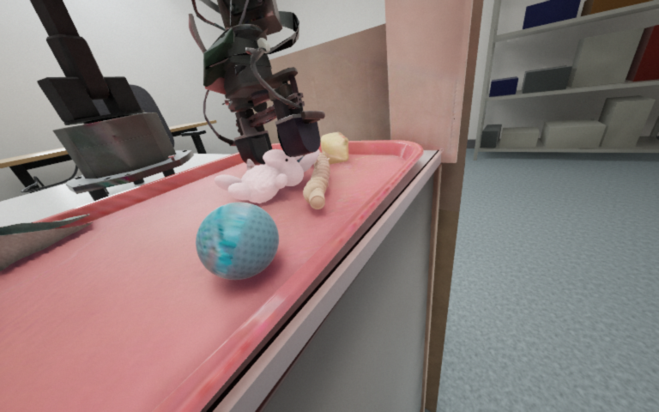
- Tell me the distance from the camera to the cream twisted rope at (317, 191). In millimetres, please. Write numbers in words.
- One hundred eighty millimetres
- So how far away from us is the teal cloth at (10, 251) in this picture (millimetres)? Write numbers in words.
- One hundred seventy-eight millimetres
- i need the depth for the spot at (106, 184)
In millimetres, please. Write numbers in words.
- Two hundred eighty-one millimetres
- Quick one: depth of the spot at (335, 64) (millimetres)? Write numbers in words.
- Three hundred fifty-five millimetres
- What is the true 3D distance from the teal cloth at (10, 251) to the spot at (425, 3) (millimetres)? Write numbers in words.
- Four hundred thirty-nine millimetres
